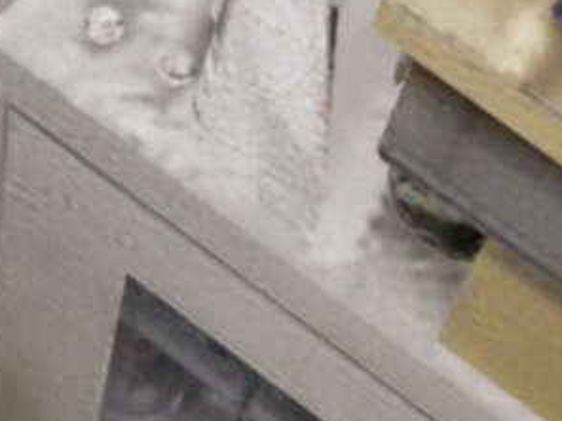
- If I'm looking through this camera, how far away is the spot at pixel [335, 374]?
- Approximately 1275 millimeters.
- Depth to the tall white cylinder near [262, 33], please.
- It's about 1121 millimeters away.
- the depth at the carton near [545, 338]?
- Roughly 1119 millimeters from the viewpoint.
- How much farther from the viewer is the spot at pixel [99, 292] than the spot at pixel [318, 110]?
- Just about 276 millimeters.
- Would the spot at pixel [166, 63] be more than 3000 millimeters from the camera in this shot?
- Nope.
- Estimate how far the spot at pixel [99, 292] lies from the tall white cylinder near [262, 33] in the physical scene.
- Best guess: 362 millimeters.
- The spot at pixel [538, 201] to the carton near [545, 338], how far?
- Roughly 113 millimeters in a straight line.
